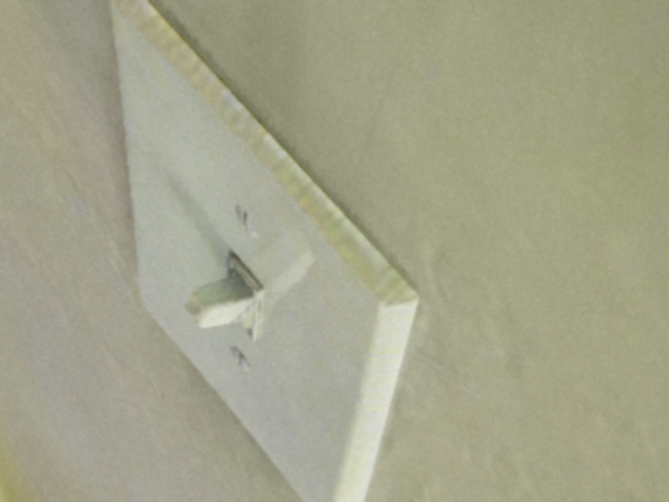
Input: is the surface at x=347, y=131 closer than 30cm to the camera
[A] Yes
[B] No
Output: A
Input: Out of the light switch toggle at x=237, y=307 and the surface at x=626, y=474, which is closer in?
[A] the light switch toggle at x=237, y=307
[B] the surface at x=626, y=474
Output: B
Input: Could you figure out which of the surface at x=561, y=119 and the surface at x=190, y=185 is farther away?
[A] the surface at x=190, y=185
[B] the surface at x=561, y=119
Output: A
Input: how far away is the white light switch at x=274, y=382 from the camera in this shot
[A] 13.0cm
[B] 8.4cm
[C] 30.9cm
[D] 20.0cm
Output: C
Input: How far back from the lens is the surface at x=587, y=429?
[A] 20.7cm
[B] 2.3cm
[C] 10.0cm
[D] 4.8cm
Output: A
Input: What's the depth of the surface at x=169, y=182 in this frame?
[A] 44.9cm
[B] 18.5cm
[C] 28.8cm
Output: C
